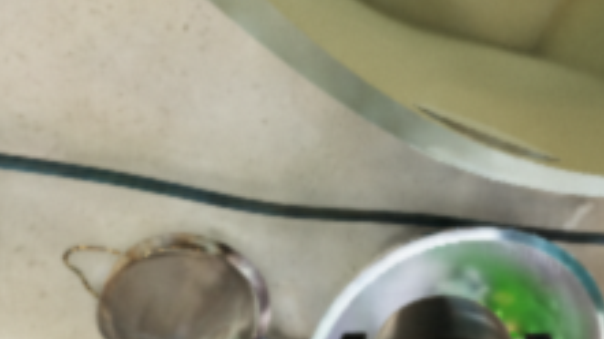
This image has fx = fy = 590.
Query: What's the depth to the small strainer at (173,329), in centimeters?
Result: Approx. 34.7 centimeters.
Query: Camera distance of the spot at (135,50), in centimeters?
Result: Approx. 35.9 centimeters.
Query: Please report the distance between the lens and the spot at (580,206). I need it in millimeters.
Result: Approx. 398 millimeters.
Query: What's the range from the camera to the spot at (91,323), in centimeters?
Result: Approx. 41.2 centimeters.
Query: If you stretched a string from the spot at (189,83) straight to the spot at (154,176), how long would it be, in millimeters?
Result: Approx. 62 millimeters.
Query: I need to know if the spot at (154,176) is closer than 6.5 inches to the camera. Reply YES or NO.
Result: NO.
